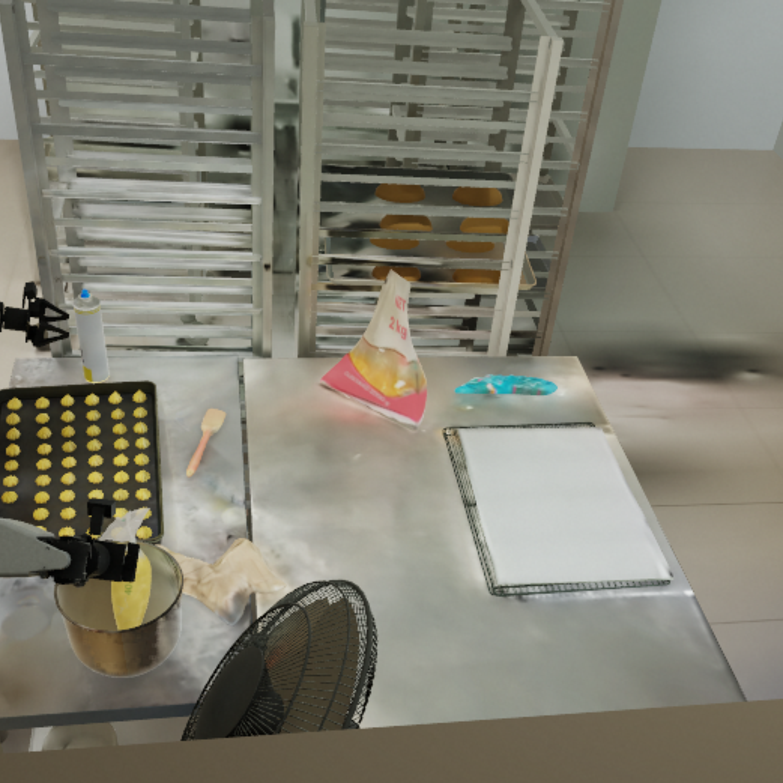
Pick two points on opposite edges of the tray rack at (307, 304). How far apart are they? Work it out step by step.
Physical size ≈ 61.8 cm
Edges: (297, 176), (537, 181)
Size in the image = √((537 - 297)² + (181 - 176)²) = 240 px
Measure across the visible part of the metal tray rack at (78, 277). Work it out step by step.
Physical size ≈ 59.7 cm
Edges: (24, 181), (273, 181)
Size in the image = 273 - 24 = 249 px
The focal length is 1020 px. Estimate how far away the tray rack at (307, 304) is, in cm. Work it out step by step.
Distance from the camera = focal length × physical size / size in the image = 1020 × 61.8 / 240 = 262.6 cm
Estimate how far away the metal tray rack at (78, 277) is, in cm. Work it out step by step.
Distance from the camera = focal length × physical size / size in the image = 1020 × 59.7 / 249 = 244.6 cm
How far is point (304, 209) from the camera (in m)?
2.632
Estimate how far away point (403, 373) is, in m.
2.679
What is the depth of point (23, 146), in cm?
240.6
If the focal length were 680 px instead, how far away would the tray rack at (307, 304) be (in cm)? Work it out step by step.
Distance from the camera = focal length × physical size / size in the image = 680 × 61.8 / 240 = 175.1 cm
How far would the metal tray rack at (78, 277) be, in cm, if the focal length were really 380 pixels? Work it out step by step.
Distance from the camera = focal length × physical size / size in the image = 380 × 59.7 / 249 = 91.1 cm
